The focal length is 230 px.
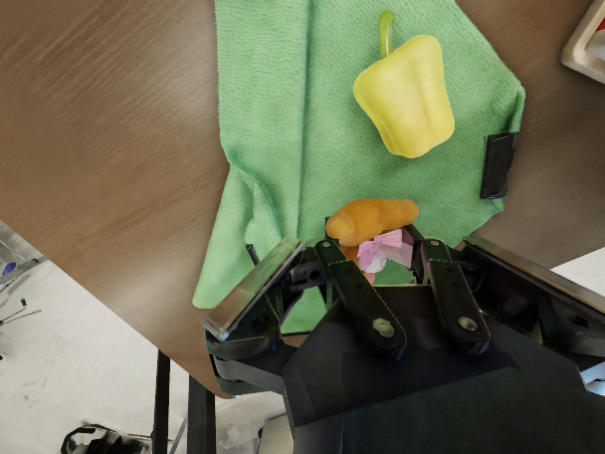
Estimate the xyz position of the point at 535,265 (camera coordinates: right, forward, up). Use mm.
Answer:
(97, 89, -15)

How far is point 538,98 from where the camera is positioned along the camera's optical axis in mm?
139

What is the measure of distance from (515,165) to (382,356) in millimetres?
188

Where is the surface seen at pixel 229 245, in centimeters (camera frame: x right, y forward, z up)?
(-5.7, 20.0, -1.3)

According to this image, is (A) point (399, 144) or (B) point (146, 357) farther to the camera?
(B) point (146, 357)

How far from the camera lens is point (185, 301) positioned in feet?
0.812

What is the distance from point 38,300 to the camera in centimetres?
131.8

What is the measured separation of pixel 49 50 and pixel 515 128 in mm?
313

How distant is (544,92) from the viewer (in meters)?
0.137

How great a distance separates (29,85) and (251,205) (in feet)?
0.555

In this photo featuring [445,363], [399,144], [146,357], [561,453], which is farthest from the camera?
[146,357]

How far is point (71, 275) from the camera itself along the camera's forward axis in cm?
24.4

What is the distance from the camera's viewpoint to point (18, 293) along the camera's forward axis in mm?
1308

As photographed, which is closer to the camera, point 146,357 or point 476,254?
point 476,254

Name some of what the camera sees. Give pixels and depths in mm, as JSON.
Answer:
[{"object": "yellow bell pepper", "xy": [384, 94], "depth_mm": 109}]

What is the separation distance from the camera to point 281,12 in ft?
0.408

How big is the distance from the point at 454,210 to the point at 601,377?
0.127 meters

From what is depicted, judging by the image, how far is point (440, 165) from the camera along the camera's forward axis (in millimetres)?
164
